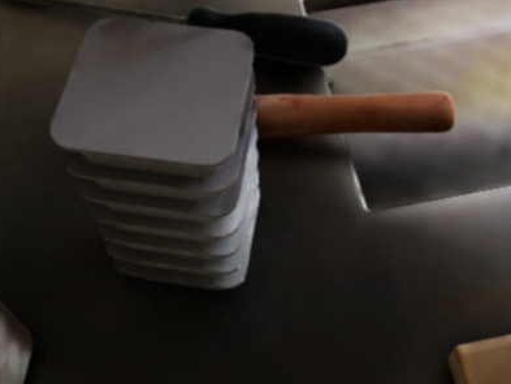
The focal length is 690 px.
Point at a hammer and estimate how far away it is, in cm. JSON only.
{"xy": [317, 112], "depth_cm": 41.2}
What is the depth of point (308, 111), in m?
0.413
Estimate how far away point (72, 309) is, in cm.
37.7
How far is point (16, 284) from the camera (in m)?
0.386
